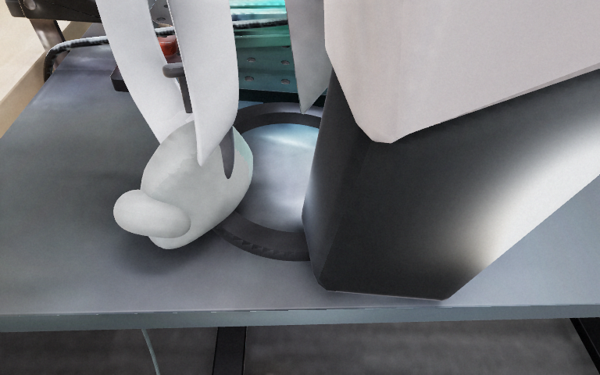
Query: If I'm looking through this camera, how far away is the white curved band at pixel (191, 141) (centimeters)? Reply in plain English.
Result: Maybe 12.6 centimetres.
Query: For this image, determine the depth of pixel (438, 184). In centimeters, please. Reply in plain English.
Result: Estimated at 8.6 centimetres.
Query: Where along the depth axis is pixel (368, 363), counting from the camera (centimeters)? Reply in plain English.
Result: Around 82.7 centimetres.
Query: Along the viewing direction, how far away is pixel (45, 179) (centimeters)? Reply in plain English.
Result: That's 17.1 centimetres.
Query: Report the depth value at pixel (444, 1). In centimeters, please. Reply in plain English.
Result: Pixel (444, 1) sits about 4.8 centimetres away.
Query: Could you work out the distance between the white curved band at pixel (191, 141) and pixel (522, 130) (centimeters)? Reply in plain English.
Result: Just about 10.4 centimetres.
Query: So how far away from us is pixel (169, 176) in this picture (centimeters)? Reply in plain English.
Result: Somewhere near 12.5 centimetres.
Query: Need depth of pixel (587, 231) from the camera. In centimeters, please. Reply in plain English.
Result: The camera is 18.9 centimetres from pixel (587, 231).
